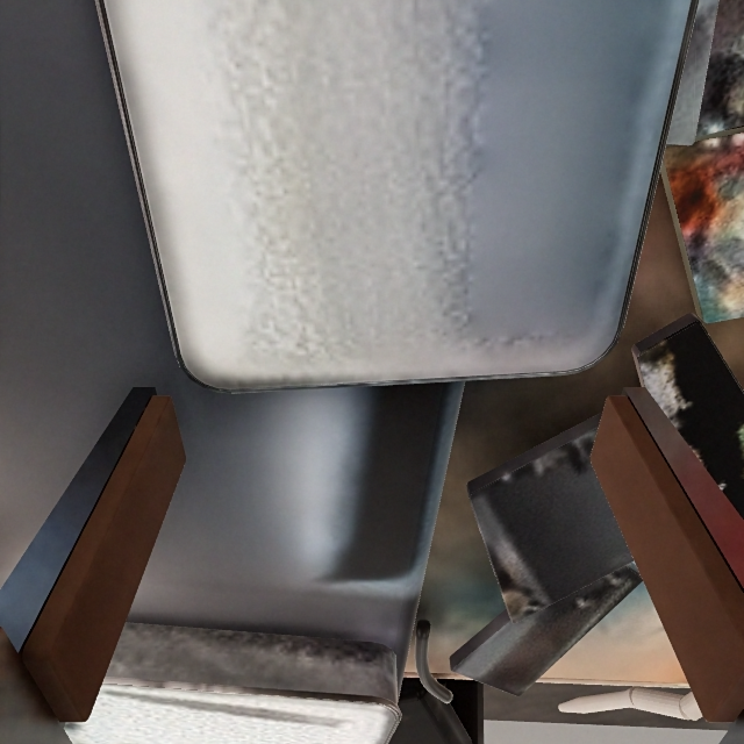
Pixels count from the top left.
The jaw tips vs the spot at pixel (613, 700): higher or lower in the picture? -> higher
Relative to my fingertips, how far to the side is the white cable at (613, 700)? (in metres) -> right: 0.098 m
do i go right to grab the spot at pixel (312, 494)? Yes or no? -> no
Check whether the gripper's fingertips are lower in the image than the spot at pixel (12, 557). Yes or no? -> no
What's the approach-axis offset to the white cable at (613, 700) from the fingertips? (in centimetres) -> 4.6 cm
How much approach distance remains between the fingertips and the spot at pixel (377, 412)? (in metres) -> 0.007 m
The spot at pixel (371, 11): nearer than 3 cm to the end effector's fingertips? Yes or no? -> no
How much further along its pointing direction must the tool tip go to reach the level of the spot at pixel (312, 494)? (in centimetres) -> 0.7 cm
